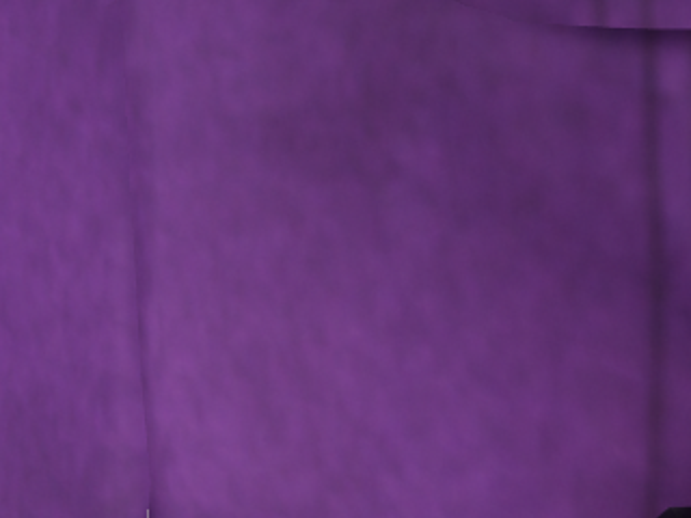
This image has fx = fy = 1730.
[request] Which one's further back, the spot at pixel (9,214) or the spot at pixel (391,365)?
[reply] spot at pixel (9,214)
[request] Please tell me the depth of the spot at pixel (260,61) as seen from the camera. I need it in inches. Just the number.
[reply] 6.5
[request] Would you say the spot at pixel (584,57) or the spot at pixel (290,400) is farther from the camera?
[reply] spot at pixel (290,400)
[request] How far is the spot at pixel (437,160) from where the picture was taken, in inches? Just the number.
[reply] 6.1
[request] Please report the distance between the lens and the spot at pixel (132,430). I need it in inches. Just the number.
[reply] 7.5
